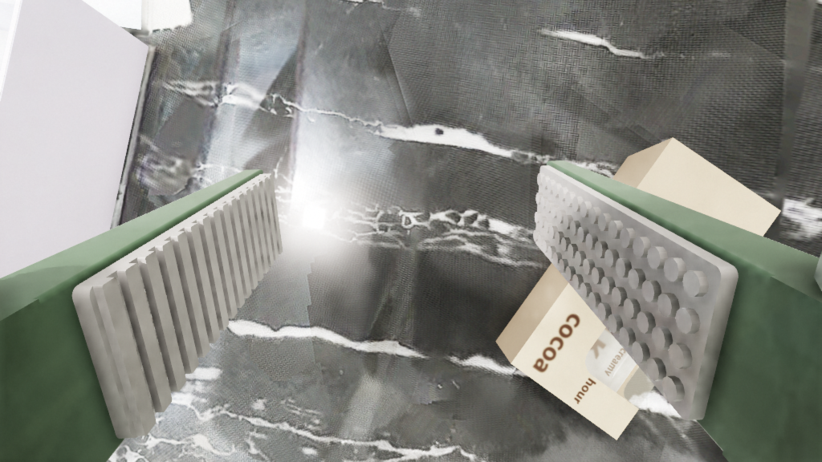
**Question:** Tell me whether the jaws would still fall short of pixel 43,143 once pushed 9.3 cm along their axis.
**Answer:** nope

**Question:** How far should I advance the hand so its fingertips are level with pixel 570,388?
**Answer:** 8 mm

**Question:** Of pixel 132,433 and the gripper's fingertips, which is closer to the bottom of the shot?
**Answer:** pixel 132,433

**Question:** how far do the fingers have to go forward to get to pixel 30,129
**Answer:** 38 mm

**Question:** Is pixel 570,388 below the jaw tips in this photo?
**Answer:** yep

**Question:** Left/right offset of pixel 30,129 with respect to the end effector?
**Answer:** 132 mm to the left

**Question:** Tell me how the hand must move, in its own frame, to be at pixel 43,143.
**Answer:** 132 mm to the left, 12 mm up and 42 mm forward

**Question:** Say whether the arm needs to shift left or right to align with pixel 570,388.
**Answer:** right

